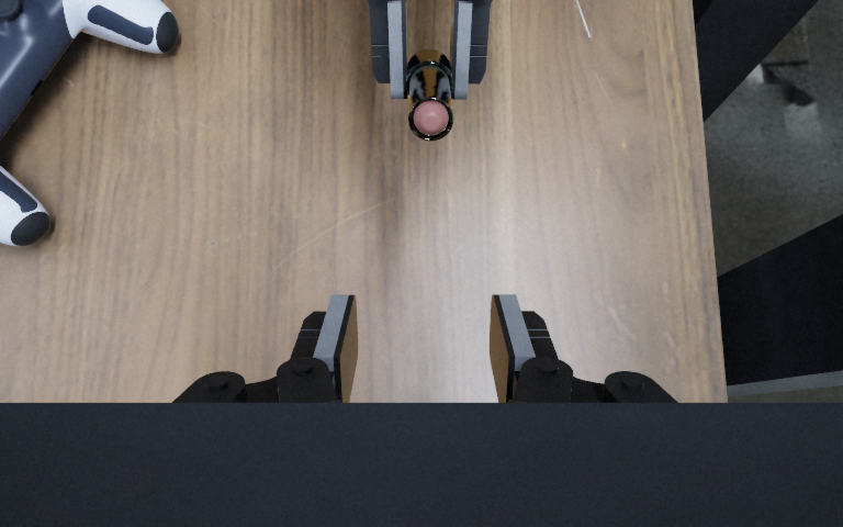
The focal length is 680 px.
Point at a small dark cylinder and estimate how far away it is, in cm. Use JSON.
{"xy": [430, 111], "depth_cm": 22.2}
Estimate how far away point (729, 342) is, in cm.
86.0
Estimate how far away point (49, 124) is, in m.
0.386
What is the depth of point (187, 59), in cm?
39.6
